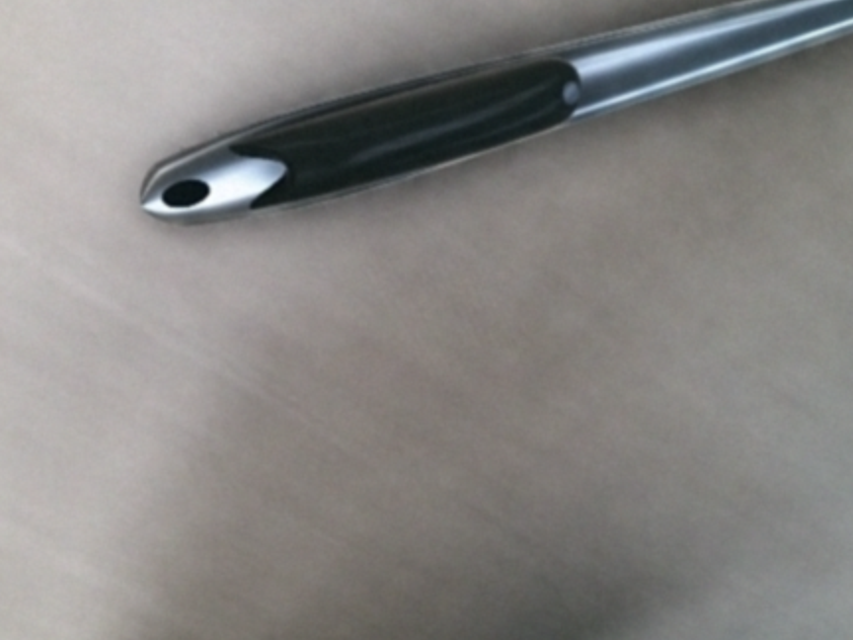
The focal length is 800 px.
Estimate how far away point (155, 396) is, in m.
0.21
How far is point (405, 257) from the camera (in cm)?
19.1
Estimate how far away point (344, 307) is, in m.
0.20
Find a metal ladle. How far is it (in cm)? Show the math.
Location: (468, 113)
Edge pixels: (547, 47), (568, 124)
Span in the image = sqrt((568 - 547)^2 + (124 - 47)^2) = 80 px
True span ≈ 1.5 cm
Distance = focal length * true span / span in the image = 800 * 1.5 / 80 = 15.0 cm
